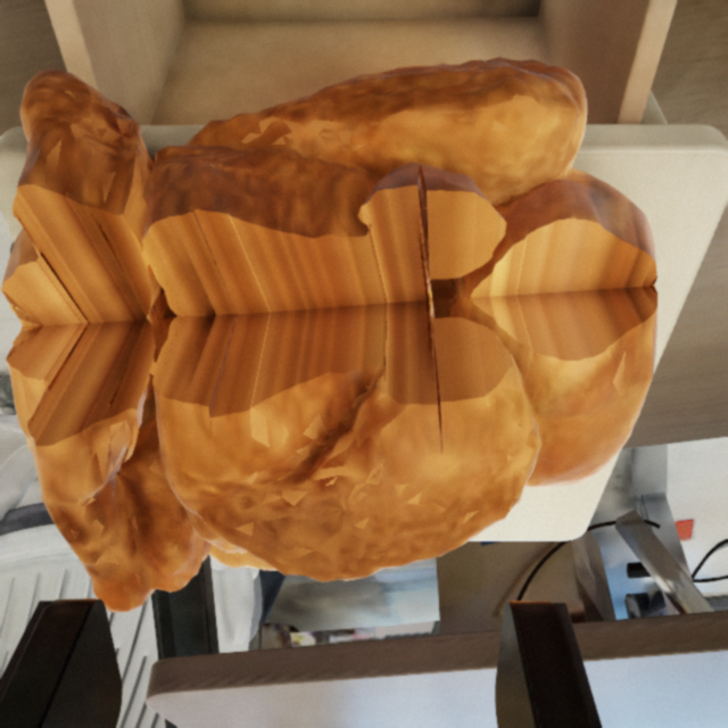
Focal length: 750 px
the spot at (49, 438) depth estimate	10.6 centimetres
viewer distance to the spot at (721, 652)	28.5 centimetres
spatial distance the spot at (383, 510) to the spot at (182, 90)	13.0 centimetres
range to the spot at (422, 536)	11.5 centimetres
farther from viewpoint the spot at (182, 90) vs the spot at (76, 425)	the spot at (182, 90)
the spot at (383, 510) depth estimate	11.2 centimetres
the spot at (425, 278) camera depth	12.1 centimetres
